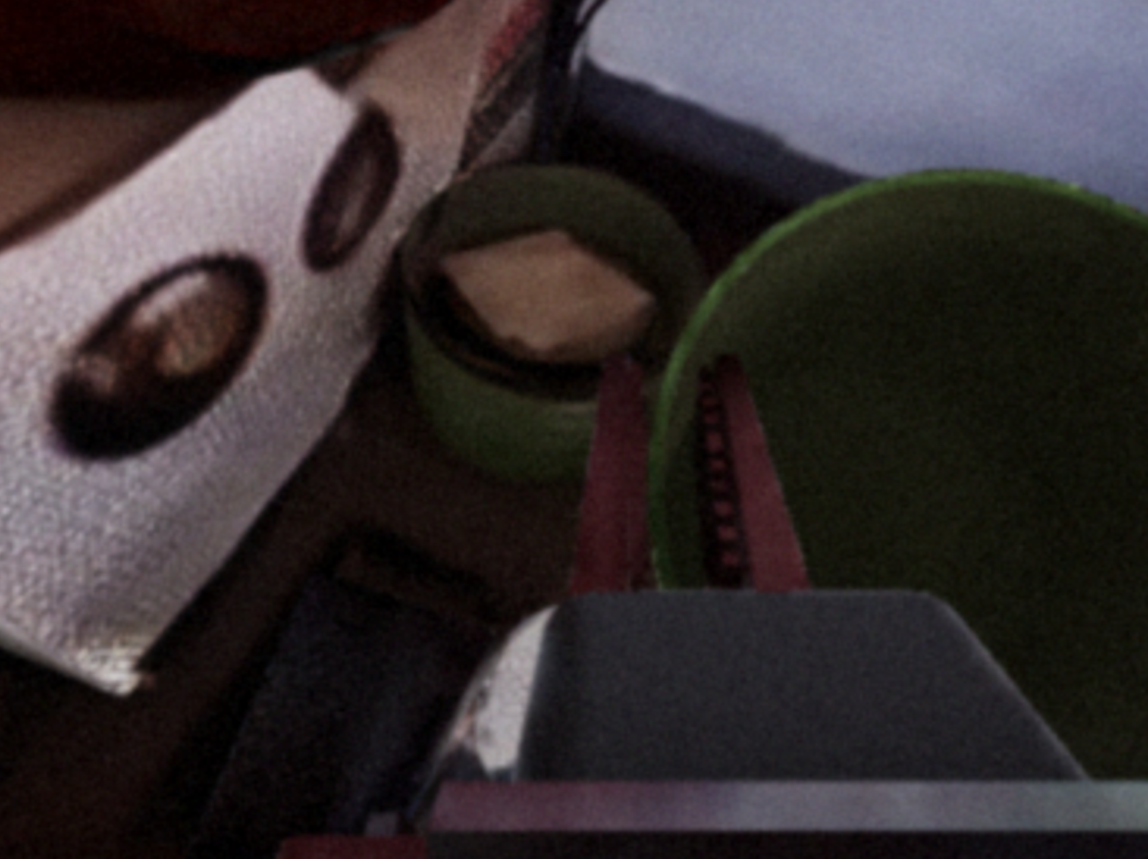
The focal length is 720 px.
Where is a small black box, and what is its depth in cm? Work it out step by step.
Position in the image: (403, 681)
Edges: (247, 717), (423, 795)
Size in the image = √((423 − 247)² + (795 − 717)²) = 193 px
Physical size ≈ 5.3 cm
Distance = focal length × physical size ÷ size in the image = 720 × 5.3 ÷ 193 = 19.8 cm
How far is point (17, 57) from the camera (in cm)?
12.5
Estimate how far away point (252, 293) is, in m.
0.18
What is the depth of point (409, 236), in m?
0.26
